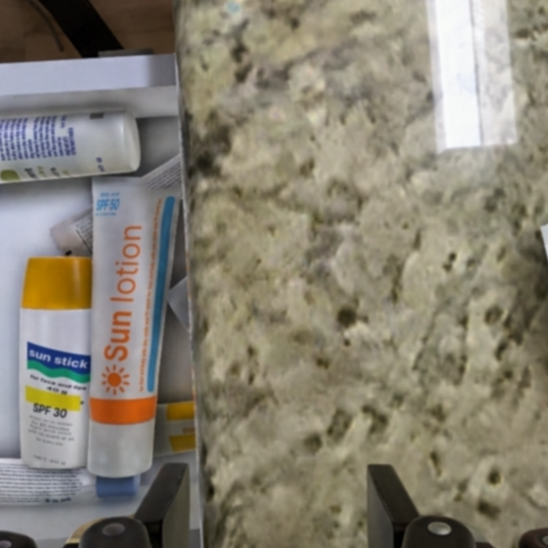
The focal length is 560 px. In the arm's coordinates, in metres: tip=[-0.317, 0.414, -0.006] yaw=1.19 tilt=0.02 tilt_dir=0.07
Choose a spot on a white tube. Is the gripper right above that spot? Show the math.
White tube: at (126, 337)
Where the gripper would land: (278, 433)
Gap right in the picture ≈ -0.080 m
Gap up in the picture ≈ 0.021 m
Picture right, in the arm's axes = (cos(yaw), sin(yaw)) = (cos(1.19), sin(1.19)) = (0.372, 0.928)
Picture up, in the arm's axes = (-sin(yaw), cos(yaw)) = (-0.928, 0.372)
Move = gap right × picture right + gap up × picture up = -0.080 × (0.372, 0.928) + 0.021 × (-0.928, 0.372) = (-0.049, -0.066) m
Goal = tip + move = (-0.317, 0.414) + (-0.049, -0.066) = (-0.366, 0.348) m
Length of the move = √((-0.049)² + (-0.066)²) = 0.082 m
Lined up (within 0.02 m)? 0.082 ≥ 0.02, so no
